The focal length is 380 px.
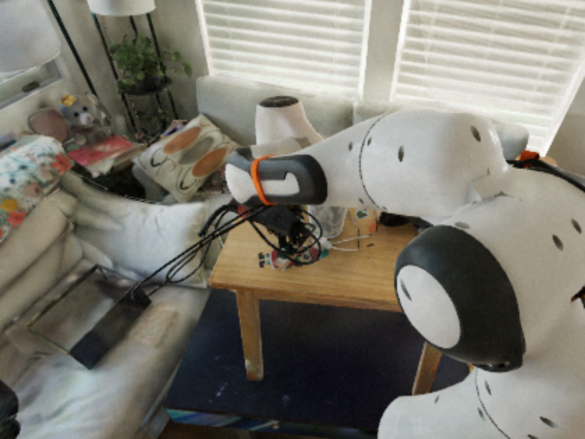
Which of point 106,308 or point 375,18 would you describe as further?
point 375,18

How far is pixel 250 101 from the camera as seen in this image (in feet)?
6.548

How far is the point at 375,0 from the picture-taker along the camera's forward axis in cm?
170.3

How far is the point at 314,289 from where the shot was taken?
0.826 metres

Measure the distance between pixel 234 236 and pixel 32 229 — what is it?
3.357ft

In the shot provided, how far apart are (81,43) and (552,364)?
8.053 ft

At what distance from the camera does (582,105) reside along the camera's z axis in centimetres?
165.7

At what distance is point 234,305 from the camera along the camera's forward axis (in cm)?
145.6

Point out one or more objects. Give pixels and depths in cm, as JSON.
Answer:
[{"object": "red book", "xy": [94, 159], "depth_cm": 192.4}, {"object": "potted plant", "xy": [148, 77], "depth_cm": 206.1}, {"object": "patterned cushion", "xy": [183, 174], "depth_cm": 187.4}]

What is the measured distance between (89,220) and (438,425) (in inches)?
64.63

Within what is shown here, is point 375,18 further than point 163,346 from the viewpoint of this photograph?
Yes

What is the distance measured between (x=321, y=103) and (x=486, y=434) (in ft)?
5.768

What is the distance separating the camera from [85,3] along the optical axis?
210.9cm

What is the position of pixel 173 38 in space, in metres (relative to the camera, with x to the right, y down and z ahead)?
(-0.612, -0.961, 2.162)

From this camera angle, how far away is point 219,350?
1.323m

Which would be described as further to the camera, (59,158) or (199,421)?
(59,158)

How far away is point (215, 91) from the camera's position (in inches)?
80.22

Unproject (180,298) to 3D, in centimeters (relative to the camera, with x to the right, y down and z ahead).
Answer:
(-43.3, 32.0, 157.9)
